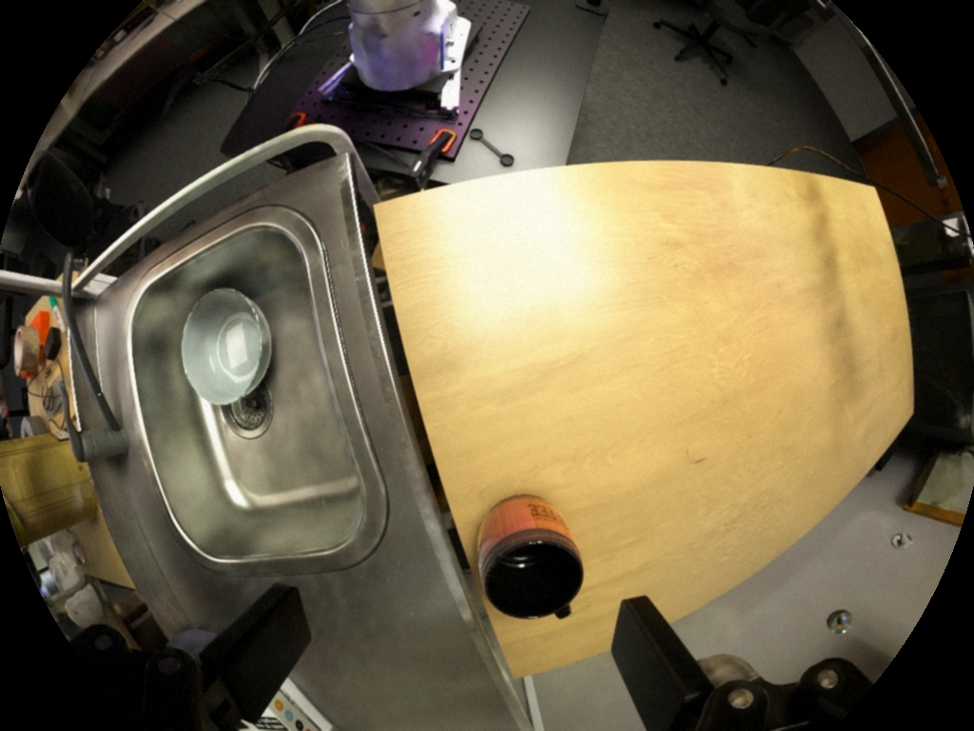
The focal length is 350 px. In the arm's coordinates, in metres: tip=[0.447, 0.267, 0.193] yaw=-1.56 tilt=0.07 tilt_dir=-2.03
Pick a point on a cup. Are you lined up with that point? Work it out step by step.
Cup: pixel (530, 586)
Going straight down, the gripper lands at: (462, 432)
Offset right in the picture ≈ 0.065 m
Offset up in the picture ≈ -0.157 m
Picture right, in the arm's axes = (cos(yaw), sin(yaw)) = (cos(-1.56), sin(-1.56)) = (0.011, -1.000)
Picture up, in the arm's axes = (-sin(yaw), cos(yaw)) = (1.000, 0.011)
Move = offset right × picture right + offset up × picture up = 0.065 × (0.011, -1.000) + (-0.157) × (1.000, 0.011) = (-0.156, -0.067) m
New position = tip + move = (0.447, 0.267) + (-0.156, -0.067) = (0.291, 0.200) m
Distance to move = √((-0.156)² + (-0.067)²) = 0.170 m
Lined up (within 0.02 m)? 0.170 ≥ 0.02, so no
